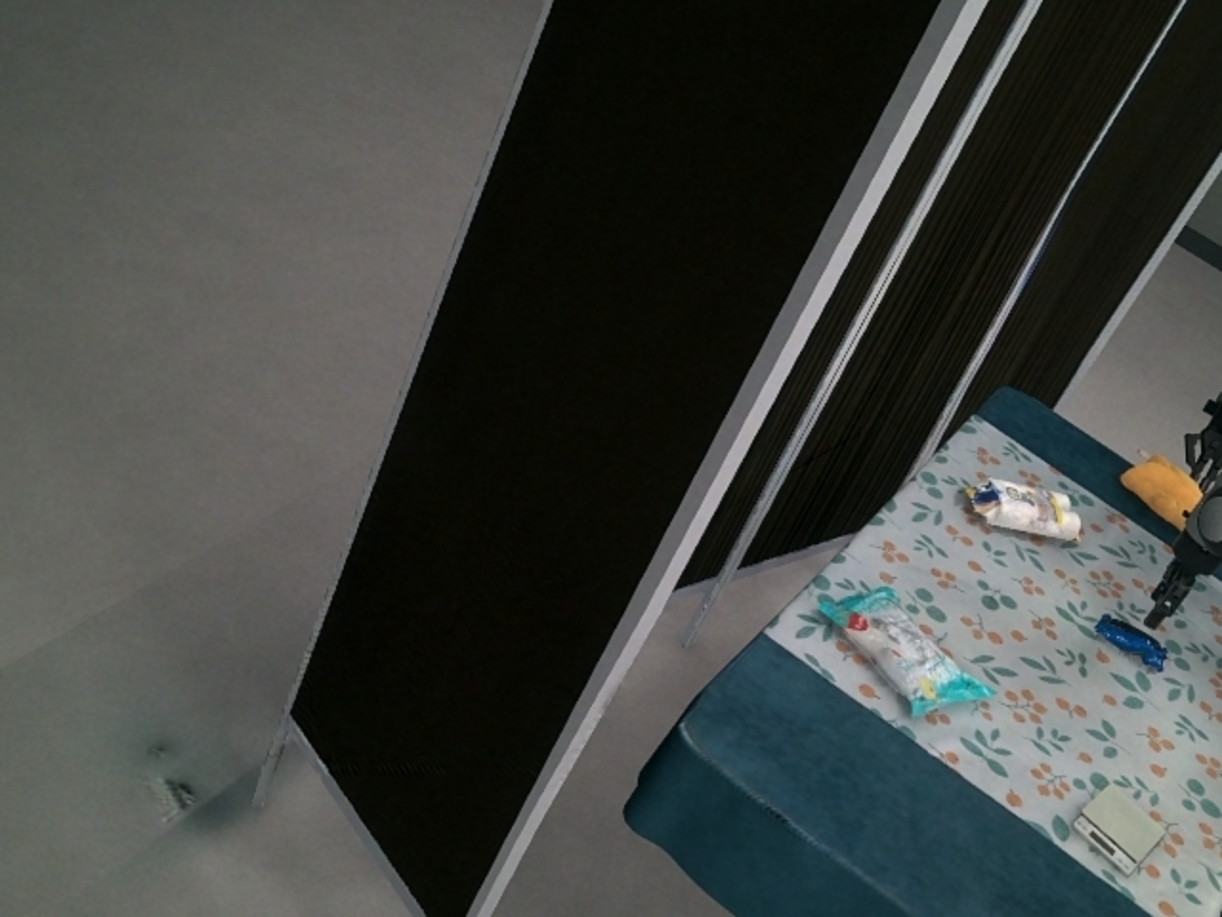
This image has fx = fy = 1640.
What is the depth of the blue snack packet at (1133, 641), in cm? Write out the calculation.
Actual span: about 11.8 cm
Edge pixels: (1098, 621), (1164, 659)
Apparent span = sqrt((1164 - 1098)^2 + (659 - 621)^2) = 76 px
Depth = focal length * actual span / apparent span = 1640 * 11.8 / 76 = 254.6 cm
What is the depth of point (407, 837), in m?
2.33
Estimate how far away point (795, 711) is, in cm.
218.0
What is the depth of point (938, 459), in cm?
283.8
